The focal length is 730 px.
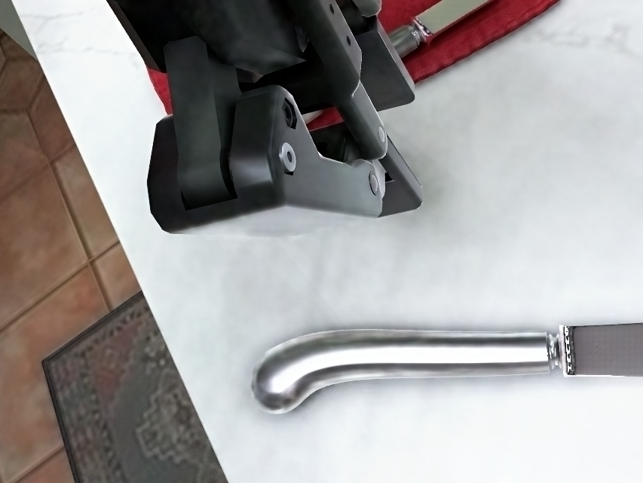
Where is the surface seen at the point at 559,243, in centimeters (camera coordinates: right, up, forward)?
(8.7, -0.1, 26.4)

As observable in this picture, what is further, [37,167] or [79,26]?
[37,167]

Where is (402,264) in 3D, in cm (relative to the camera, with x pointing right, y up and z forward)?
(3.2, -0.9, 28.5)

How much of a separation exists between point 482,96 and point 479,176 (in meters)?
0.04

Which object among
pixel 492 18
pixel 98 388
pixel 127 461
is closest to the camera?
pixel 492 18

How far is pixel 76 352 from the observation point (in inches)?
60.28

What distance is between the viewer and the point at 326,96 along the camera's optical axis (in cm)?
17.0

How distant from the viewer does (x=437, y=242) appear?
28.3cm

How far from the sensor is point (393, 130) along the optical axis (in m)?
0.32

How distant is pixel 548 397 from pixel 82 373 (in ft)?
4.58

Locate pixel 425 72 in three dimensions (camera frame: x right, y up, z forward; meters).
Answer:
(0.045, 0.074, 0.316)

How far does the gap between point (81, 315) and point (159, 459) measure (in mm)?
396

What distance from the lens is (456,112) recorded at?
1.003ft

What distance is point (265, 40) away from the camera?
0.462ft

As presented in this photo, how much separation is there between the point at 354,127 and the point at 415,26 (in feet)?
0.53

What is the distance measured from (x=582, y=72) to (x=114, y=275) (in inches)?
55.89

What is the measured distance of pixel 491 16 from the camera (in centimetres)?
31.6

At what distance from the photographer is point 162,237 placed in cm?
34.0

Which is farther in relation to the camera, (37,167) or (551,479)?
(37,167)

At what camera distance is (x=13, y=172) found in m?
1.87

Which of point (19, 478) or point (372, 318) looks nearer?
point (372, 318)

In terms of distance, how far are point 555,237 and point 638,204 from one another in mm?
31

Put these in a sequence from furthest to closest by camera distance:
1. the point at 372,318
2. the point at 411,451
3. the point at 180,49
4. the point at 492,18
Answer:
the point at 492,18 > the point at 372,318 > the point at 411,451 > the point at 180,49
